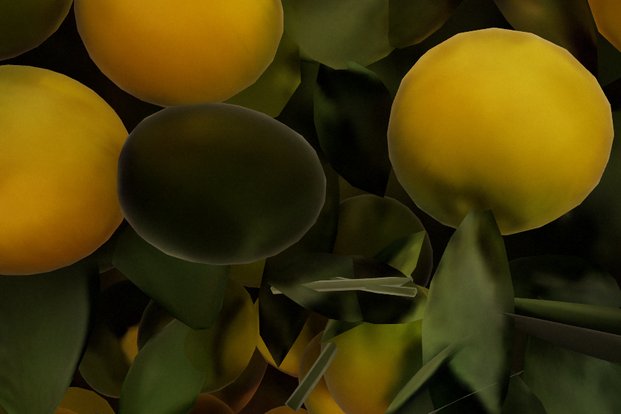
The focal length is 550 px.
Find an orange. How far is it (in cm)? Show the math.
Position in the image: (553, 115)
Endpoints: (390, 116), (611, 147)
Size in pixels = √((611 - 390)² + (147 - 116)²) = 223 px
Physical size ≈ 5.6 cm
Distance from the camera = focal length · physical size / size in pixels = 550 · 5.6 / 223 = 13.8 cm
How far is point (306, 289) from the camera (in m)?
0.142
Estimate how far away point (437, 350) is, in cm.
13.1
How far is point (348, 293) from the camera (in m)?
0.147
